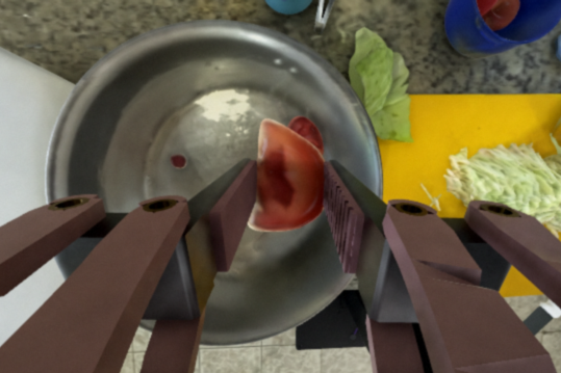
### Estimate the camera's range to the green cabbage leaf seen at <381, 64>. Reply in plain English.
From where the picture was taken, the green cabbage leaf seen at <381, 64> is about 226mm away.

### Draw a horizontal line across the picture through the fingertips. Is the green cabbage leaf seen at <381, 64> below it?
No.

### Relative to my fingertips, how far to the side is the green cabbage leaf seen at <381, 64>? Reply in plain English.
Centering the tool tip on the green cabbage leaf seen at <381, 64> calls for a sideways translation of 98mm to the right.

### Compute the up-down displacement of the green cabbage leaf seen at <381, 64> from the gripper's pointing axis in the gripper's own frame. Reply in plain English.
In the gripper frame, the green cabbage leaf seen at <381, 64>'s up/down displacement from the approach line is 78mm up.

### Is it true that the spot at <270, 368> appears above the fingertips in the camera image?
No.

